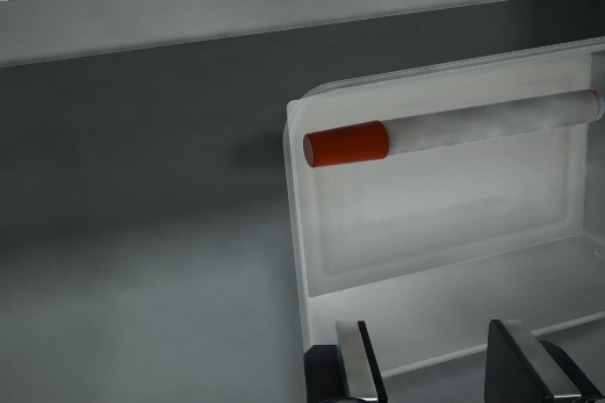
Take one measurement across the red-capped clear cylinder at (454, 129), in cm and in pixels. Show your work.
Real size ~ 1.5 cm
Endpoints: (451, 109), (457, 145)
Size in pixels = sqrt((457 - 451)**2 + (145 - 109)**2) = 36 px
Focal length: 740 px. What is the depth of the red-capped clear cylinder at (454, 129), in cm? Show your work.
Depth = focal length * real size / size in pixels = 740 * 1.5 / 36 = 30.8 cm
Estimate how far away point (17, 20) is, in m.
0.135
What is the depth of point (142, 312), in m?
0.300
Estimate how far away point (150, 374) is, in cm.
31.0
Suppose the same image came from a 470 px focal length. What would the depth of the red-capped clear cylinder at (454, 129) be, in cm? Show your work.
Depth = focal length * real size / size in pixels = 470 * 1.5 / 36 = 19.6 cm
